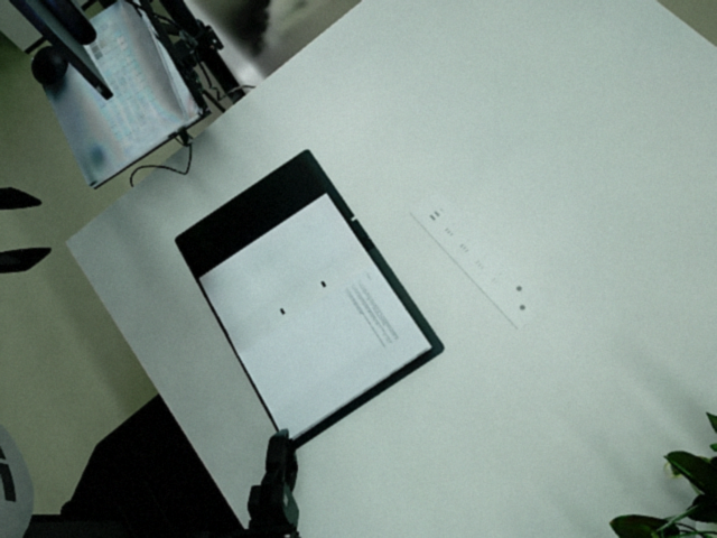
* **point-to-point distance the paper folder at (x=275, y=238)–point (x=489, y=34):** 0.59 meters
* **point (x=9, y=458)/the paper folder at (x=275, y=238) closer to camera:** point (x=9, y=458)
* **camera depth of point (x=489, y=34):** 1.37 meters
